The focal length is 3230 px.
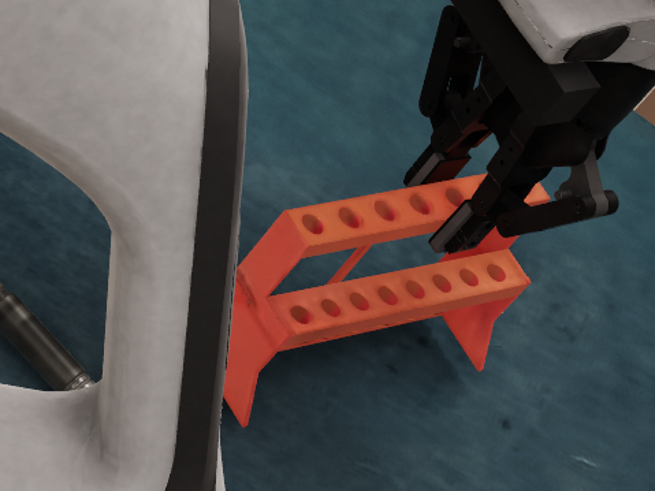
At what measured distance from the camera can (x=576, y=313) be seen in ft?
5.87

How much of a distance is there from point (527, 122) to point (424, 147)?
0.904 ft

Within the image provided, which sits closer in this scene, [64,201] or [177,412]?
[177,412]

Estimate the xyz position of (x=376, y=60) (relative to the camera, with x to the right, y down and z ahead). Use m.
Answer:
(0.028, -0.105, 1.833)

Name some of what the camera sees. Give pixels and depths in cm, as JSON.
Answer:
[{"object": "orange holder", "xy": [289, 319], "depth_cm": 155.6}]

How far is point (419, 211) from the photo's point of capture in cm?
160.1

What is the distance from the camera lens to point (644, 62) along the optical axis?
1477 mm

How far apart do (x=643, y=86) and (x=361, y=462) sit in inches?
10.11

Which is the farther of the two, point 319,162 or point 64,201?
point 319,162

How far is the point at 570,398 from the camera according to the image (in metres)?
1.74

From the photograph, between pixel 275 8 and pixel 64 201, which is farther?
pixel 275 8

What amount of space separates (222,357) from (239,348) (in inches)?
24.10

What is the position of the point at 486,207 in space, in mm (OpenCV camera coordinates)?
(77, -19, 1573)

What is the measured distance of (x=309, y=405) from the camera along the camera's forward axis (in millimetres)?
1635

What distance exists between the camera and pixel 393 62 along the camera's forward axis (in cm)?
184.0

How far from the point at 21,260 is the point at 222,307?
659 mm

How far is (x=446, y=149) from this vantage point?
158.6 centimetres

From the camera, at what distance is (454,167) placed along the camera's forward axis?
5.268 ft
